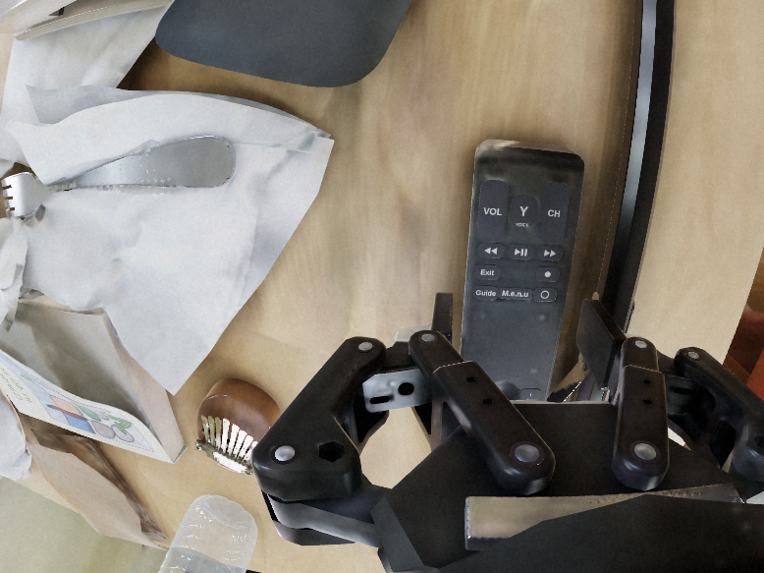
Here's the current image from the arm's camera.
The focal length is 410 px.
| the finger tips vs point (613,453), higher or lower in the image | higher |
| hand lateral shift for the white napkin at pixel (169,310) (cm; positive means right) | -17 |
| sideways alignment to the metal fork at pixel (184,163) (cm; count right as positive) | -15 |
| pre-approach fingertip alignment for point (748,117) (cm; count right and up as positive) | (+12, +10) |
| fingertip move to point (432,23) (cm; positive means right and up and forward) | (-4, +12, +2) |
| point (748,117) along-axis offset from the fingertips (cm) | 2 |
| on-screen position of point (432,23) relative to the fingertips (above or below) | above |
